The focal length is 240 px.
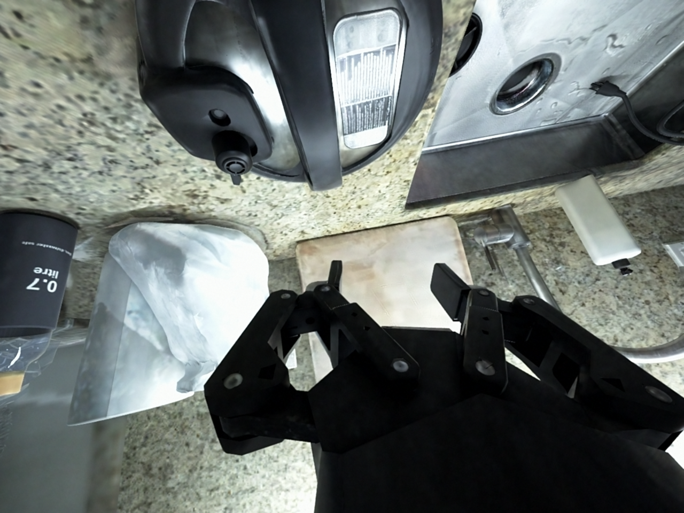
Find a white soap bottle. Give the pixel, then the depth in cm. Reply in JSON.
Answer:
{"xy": [586, 210], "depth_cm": 48.6}

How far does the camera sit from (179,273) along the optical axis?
317mm

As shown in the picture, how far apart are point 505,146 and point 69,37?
692mm

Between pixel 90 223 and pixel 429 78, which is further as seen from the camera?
pixel 90 223

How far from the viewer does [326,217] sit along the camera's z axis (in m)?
0.465

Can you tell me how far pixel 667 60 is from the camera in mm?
438

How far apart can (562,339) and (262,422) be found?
0.114m

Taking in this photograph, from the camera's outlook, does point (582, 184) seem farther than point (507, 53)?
Yes

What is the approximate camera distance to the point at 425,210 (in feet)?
1.683

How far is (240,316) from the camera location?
39.4 cm

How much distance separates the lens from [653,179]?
57.1 centimetres

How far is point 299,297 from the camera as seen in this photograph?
4.78 inches

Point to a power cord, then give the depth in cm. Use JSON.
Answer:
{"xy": [604, 90], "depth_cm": 45.8}

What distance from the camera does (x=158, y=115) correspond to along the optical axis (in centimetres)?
17.9

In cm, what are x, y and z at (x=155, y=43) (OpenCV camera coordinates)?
(-11.6, -13.3, 14.7)

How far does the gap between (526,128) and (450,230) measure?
0.969ft

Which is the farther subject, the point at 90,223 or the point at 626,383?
the point at 90,223

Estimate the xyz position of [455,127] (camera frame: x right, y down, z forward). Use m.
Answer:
(0.245, -0.278, 0.511)

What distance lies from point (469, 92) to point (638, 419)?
1.756 ft
